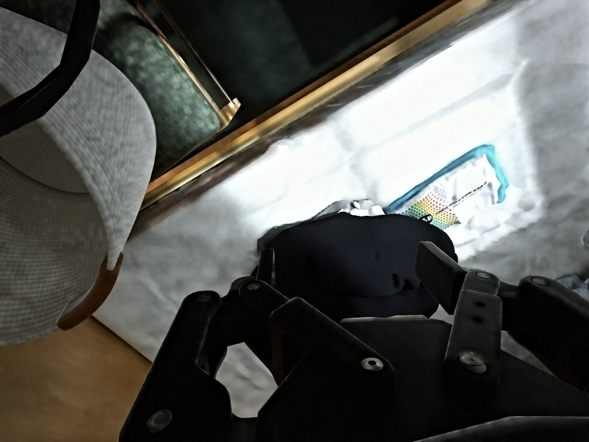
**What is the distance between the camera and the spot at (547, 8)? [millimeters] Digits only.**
555

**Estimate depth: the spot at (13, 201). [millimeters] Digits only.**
536

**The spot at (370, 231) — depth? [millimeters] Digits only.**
625

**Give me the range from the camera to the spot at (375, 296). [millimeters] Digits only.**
659

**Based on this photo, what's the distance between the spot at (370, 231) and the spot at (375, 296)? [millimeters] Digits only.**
160

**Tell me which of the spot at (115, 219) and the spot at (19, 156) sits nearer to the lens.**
spot at (115, 219)

